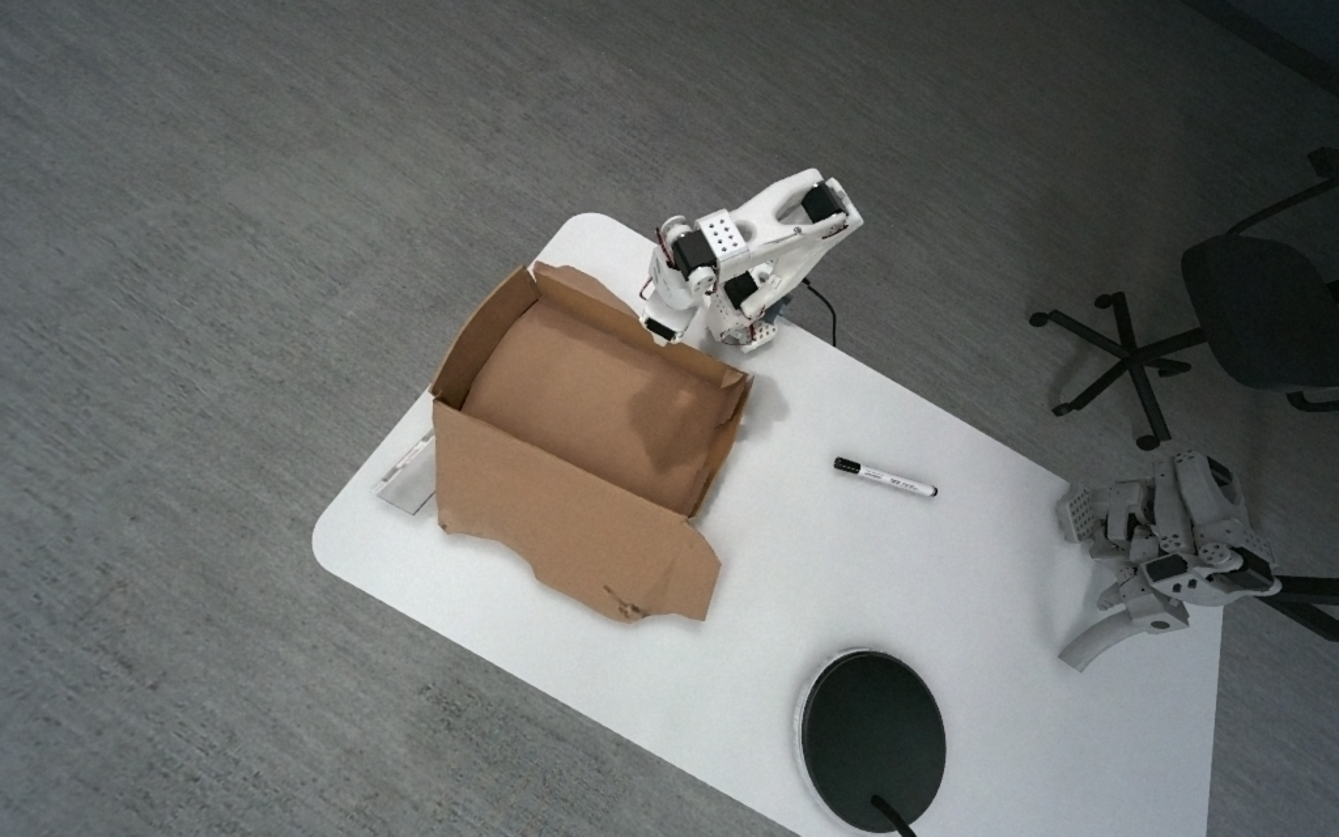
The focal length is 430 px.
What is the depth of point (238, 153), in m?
1.331
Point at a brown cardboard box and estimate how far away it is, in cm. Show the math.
Position in the image: (589, 461)
Opposite edges: (440, 363), (703, 503)
Apparent size = √((703 - 440)² + (503 - 363)²) = 298 px
Real size ≈ 32.8 cm
Distance = focal length × real size / apparent size = 430 × 32.8 / 298 = 47.3 cm
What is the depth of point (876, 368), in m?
1.519
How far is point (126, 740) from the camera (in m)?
0.934
